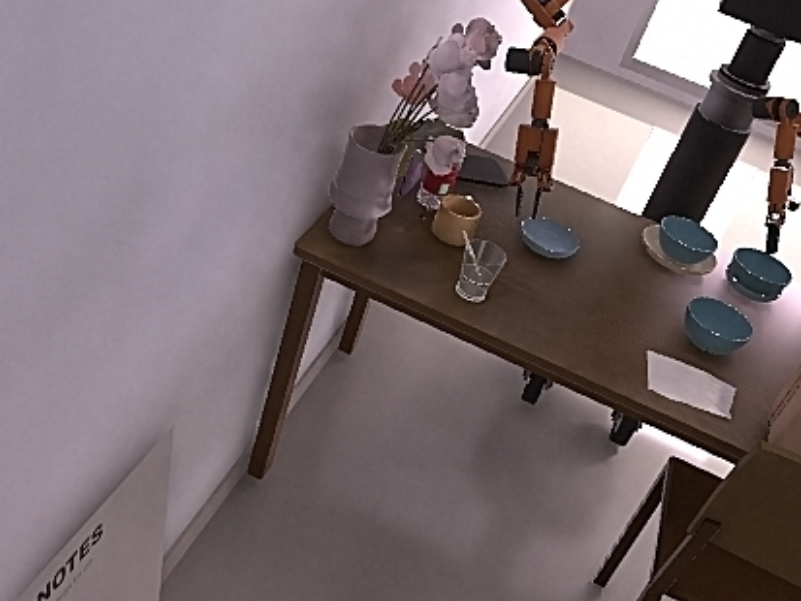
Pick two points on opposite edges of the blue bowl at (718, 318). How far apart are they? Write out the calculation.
True size ≈ 13.4 cm
Opposite edges: (685, 312), (746, 343)
Size in pixels = √((746 − 685)² + (343 − 312)²) = 68 px
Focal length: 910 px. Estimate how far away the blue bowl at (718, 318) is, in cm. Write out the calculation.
Depth = focal length × true size / size in pixels = 910 × 13.4 / 68 = 179.3 cm
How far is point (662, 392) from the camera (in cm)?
174.1
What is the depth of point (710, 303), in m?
1.949
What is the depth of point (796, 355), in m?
1.989
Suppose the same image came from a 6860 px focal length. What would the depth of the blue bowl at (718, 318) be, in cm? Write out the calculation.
Depth = focal length × true size / size in pixels = 6860 × 13.4 / 68 = 1351.8 cm
